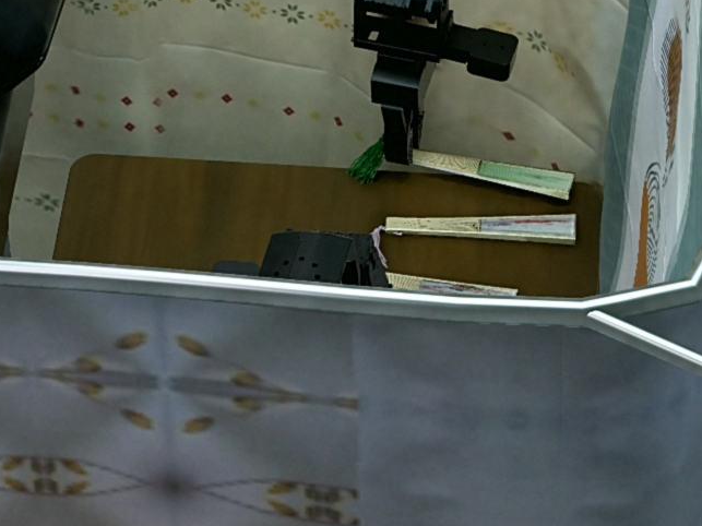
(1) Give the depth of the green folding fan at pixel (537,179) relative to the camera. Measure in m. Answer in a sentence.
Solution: The picture puts the green folding fan at pixel (537,179) at a depth of 4.25 m.
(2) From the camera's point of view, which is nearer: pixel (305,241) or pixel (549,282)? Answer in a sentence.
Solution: Between pixel (305,241) and pixel (549,282), the lens is nearest to pixel (305,241).
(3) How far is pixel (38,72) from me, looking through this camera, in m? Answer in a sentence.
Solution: From where the picture was taken, pixel (38,72) is about 4.42 m away.
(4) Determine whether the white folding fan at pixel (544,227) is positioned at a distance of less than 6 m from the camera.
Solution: yes
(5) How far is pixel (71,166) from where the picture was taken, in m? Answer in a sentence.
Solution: The picture puts pixel (71,166) at a depth of 4.32 m.
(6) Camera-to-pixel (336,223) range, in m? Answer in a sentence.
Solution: The distance between the lens and pixel (336,223) is 4.25 m.
